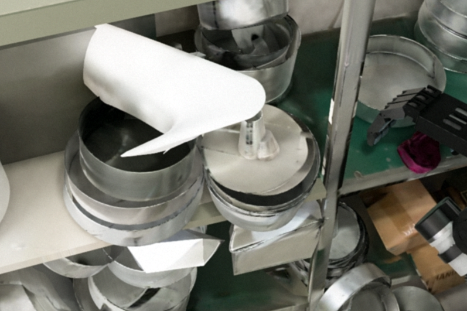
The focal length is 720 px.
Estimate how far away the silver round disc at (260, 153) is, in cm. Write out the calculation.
Actual span ~ 20.6 cm
Edges: (213, 177), (309, 130)
Span in the image = sqrt((309 - 213)**2 + (177 - 130)**2) = 107 px
Depth = focal length * actual span / span in the image = 720 * 20.6 / 107 = 138.6 cm
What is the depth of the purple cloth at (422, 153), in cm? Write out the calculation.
Actual span ~ 8.7 cm
Edges: (410, 138), (434, 168)
Span in the image = sqrt((434 - 410)**2 + (168 - 138)**2) = 38 px
Depth = focal length * actual span / span in the image = 720 * 8.7 / 38 = 164.8 cm
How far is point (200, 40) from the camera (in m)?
1.547
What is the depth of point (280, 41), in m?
1.548
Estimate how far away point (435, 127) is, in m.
1.356
